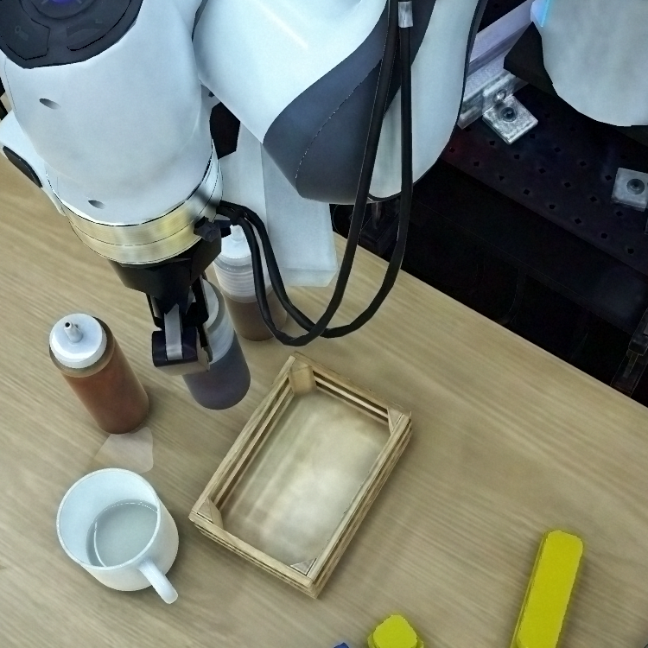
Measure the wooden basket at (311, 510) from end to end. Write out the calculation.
Actual size ≈ 16.3 cm
Edge pixels: (249, 561), (355, 381)
Apparent size = √((355 - 249)² + (561 - 381)²) = 209 px
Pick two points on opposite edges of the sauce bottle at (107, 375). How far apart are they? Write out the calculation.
Actual size ≈ 4.7 cm
Edge pixels: (77, 396), (128, 362)
Apparent size = √((128 - 77)² + (396 - 362)²) = 61 px
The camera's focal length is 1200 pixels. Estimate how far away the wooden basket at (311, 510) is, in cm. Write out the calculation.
Depth = focal length × actual size / apparent size = 1200 × 16.3 / 209 = 93.6 cm
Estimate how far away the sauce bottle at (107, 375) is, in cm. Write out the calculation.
Depth = focal length × actual size / apparent size = 1200 × 4.7 / 61 = 92.5 cm
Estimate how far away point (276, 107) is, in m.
0.543
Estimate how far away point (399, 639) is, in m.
0.880
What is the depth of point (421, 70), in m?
0.523
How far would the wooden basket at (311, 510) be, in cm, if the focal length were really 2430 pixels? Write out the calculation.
Depth = focal length × actual size / apparent size = 2430 × 16.3 / 209 = 189.5 cm
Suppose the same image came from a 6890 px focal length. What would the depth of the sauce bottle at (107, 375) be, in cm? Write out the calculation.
Depth = focal length × actual size / apparent size = 6890 × 4.7 / 61 = 530.9 cm
